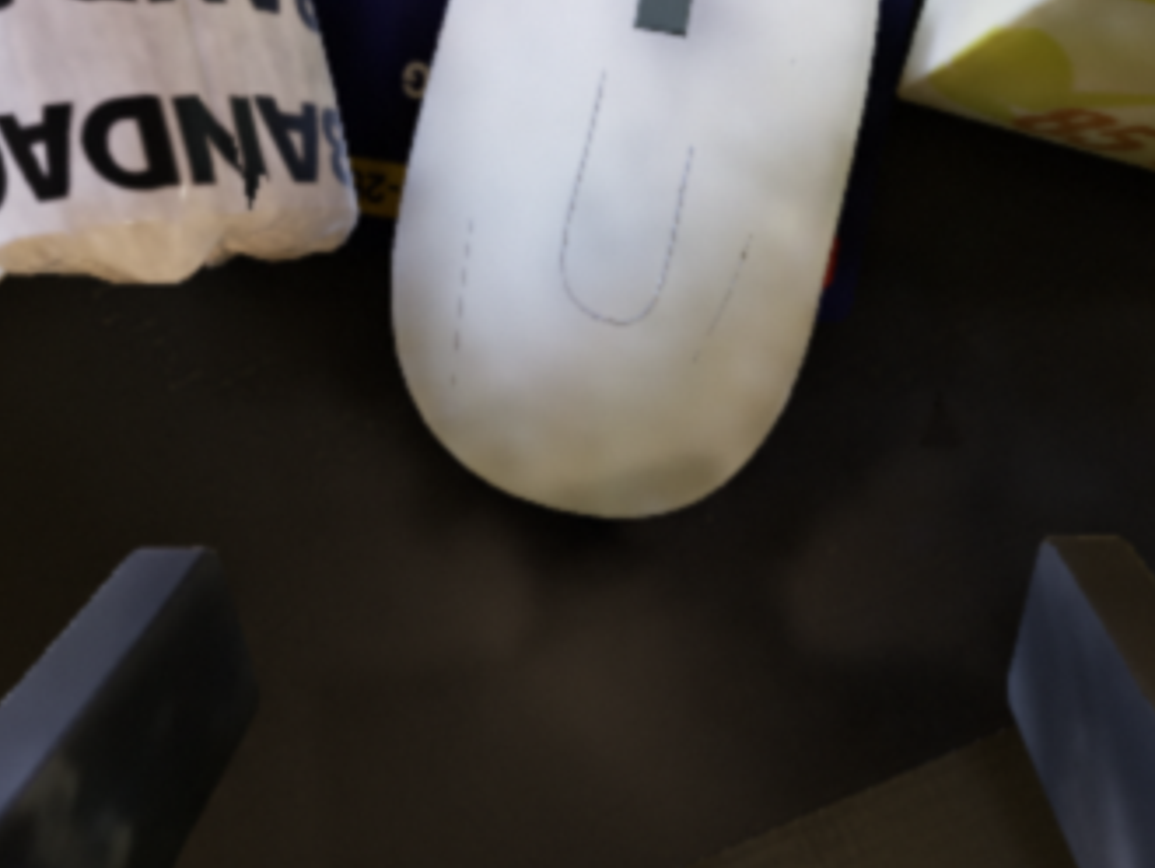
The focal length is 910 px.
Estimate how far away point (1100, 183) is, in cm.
14.8
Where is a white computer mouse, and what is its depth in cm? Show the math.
Position in the image: (617, 26)
Endpoints: (420, 121), (836, 218)
Size in the image = √((836 - 420)² + (218 - 121)²) = 427 px
Real size ≈ 5.5 cm
Depth = focal length × real size / size in the image = 910 × 5.5 / 427 = 11.7 cm
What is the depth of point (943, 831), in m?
0.986
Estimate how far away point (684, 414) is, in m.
0.124
